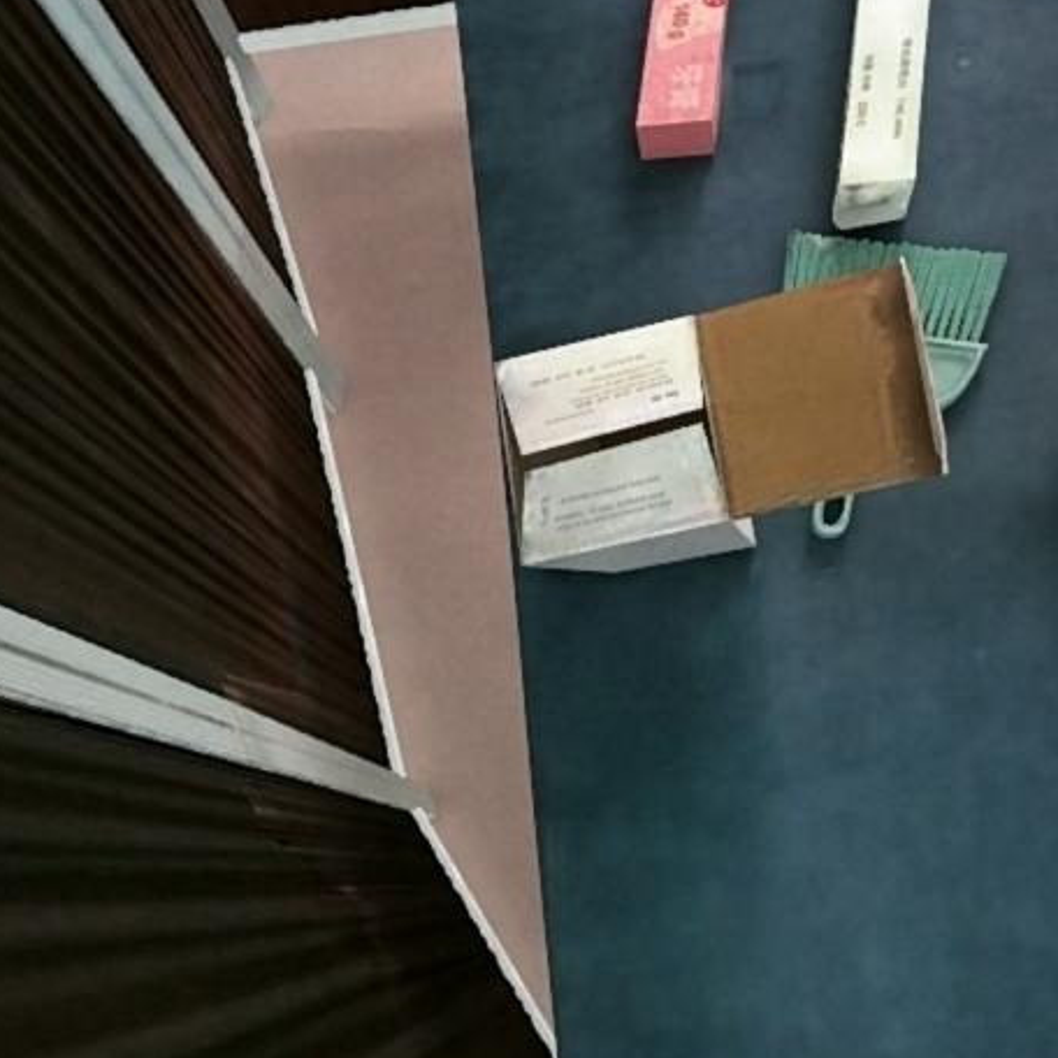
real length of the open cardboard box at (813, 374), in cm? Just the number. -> 19.9
